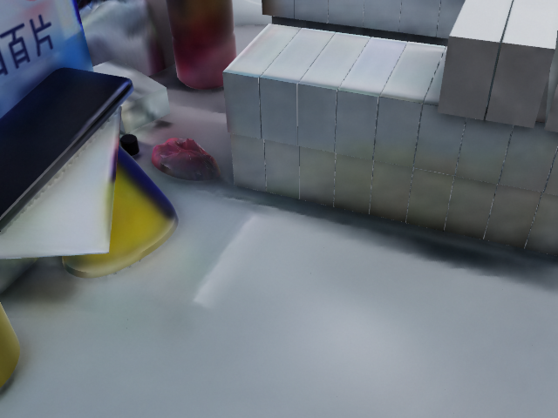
Of the two, the box at (284, 98) and the point at (450, 370), which is closest to the camera? Tell me briefly. The point at (450, 370) is closest.
What's the distance from my viewpoint to the point at (241, 19)? Tell me briefly. 75.2 cm.
I need to know which is nearer the camera, the point at (448, 119) or the point at (263, 225). Tell me briefly. The point at (448, 119) is closest.
Give me the depth of the point at (517, 123). Tell me briefly. Somewhere near 37.6 cm.
Any idea how far the point at (450, 370) is from the box at (284, 98)? Tell me briefly. That's roughly 21.3 cm.
Distance from the point at (241, 19) to the point at (491, 117)? Tell me briefly. ~44.8 cm
Estimate the distance between the camera and the point at (491, 117). Tell me briefly. Roughly 38.0 cm.
